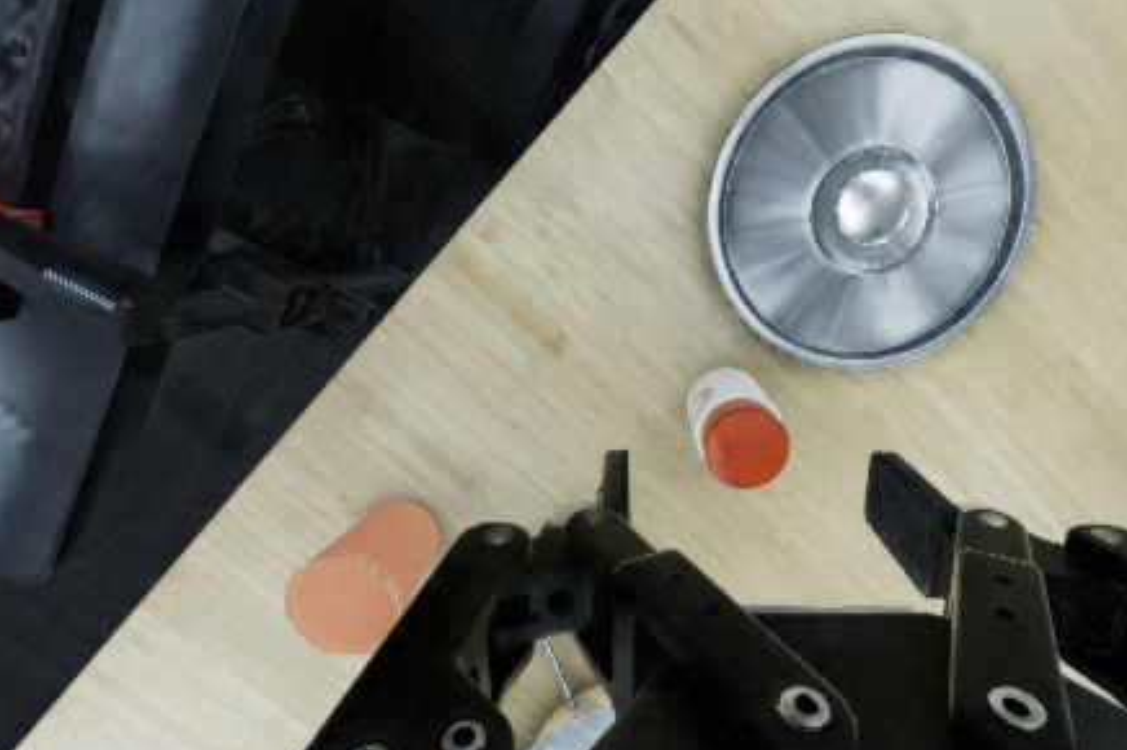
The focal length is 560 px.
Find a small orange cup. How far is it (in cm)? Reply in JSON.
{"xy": [339, 578], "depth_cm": 22.6}
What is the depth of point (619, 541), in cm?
10.6
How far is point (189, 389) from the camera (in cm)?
101.3
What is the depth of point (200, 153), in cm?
22.6
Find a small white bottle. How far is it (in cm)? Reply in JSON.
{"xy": [714, 391], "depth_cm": 20.2}
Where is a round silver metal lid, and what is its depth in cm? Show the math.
Position in the image: (859, 231)
Endpoints: (871, 34), (871, 369)
Apparent size = 369 - 34 = 335 px
True size ~ 11.9 cm
Distance = focal length * true size / apparent size = 560 * 11.9 / 335 = 19.9 cm
